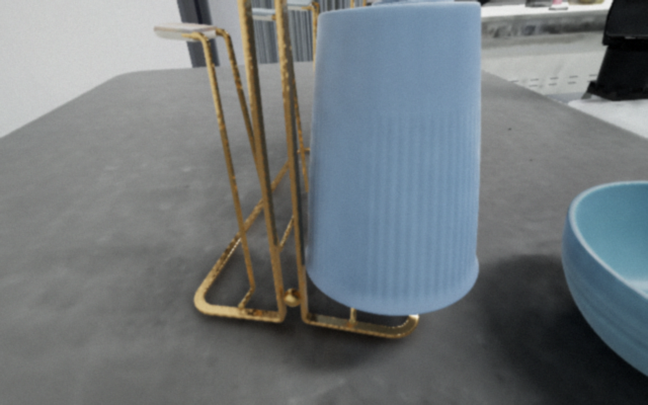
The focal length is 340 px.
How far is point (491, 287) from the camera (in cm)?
20.6
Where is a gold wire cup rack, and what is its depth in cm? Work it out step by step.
Position in the image: (292, 297)
Edges: (223, 29), (311, 324)
Size in pixels = sqrt((311 - 223)^2 + (324 - 29)^2) = 308 px
Real size: about 15.2 cm
Distance from the camera = focal length * real size / size in pixels = 340 * 15.2 / 308 = 16.8 cm
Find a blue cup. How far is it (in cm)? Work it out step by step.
Position in the image: (373, 181)
Edges: (390, 315), (395, 4)
Size in pixels = sqrt((395 - 390)^2 + (315 - 4)^2) = 311 px
Real size: about 10.8 cm
Distance from the camera = focal length * real size / size in pixels = 340 * 10.8 / 311 = 11.8 cm
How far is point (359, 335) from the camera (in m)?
0.18
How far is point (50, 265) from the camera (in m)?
0.24
